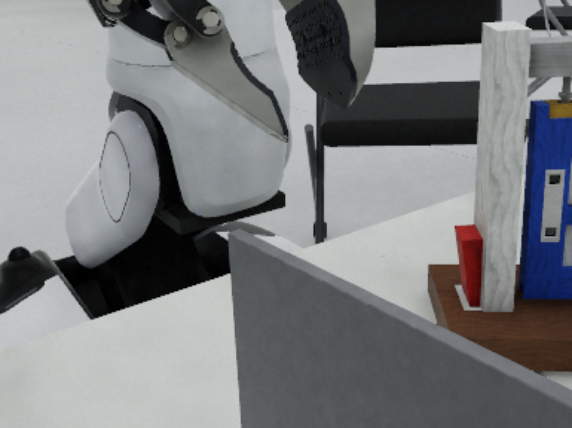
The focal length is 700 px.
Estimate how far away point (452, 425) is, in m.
0.155
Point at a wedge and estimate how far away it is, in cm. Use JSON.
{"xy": [468, 250], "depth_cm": 48.5}
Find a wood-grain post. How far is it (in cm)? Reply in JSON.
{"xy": [501, 122], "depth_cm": 44.7}
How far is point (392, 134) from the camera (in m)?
1.528
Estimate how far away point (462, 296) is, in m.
0.511
